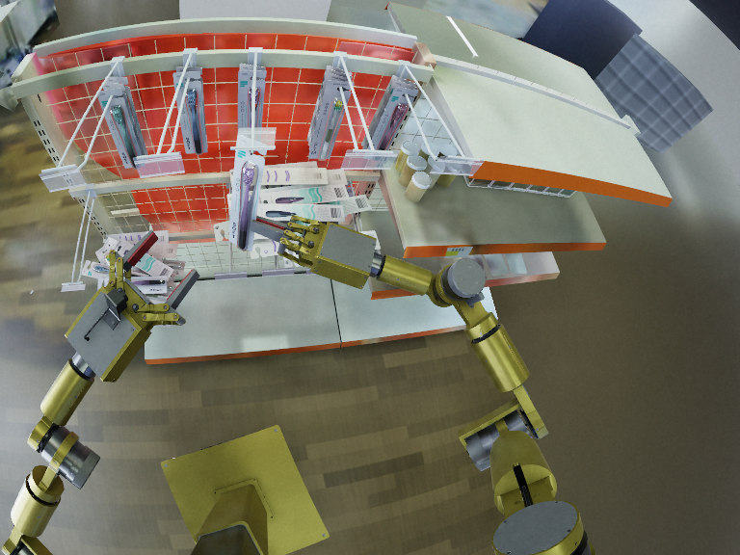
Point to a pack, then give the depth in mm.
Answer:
(327, 133), 697 mm

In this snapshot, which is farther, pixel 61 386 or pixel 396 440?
pixel 396 440

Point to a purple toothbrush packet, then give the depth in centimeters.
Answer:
(244,178), 49.7 centimeters

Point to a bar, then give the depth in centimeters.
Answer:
(69, 79), 42.3 centimeters

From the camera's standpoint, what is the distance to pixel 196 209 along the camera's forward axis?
3.639 ft

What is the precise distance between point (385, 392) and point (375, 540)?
29.63 inches

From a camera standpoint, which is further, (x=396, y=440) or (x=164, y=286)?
(x=396, y=440)

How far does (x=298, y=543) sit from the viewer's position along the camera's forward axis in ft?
3.478

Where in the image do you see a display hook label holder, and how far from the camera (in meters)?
(89, 189), 0.700 meters

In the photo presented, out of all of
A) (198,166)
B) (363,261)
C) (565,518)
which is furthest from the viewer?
(198,166)

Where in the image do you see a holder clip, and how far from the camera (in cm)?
(53, 183), 35.1 cm

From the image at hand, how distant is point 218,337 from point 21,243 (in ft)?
4.757

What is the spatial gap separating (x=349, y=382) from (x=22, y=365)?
5.733 ft

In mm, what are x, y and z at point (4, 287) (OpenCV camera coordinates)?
(-2053, 57, 1226)

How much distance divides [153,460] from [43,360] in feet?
2.539

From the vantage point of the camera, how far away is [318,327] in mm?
1573

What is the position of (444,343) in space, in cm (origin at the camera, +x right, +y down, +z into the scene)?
(40.4, 35.7, 186.8)

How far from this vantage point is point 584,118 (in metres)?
0.843

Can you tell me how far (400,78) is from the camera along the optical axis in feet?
2.105

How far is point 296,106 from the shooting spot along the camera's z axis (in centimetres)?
80.7

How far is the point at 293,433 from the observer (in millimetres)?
1480

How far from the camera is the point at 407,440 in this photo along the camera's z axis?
1.606 metres
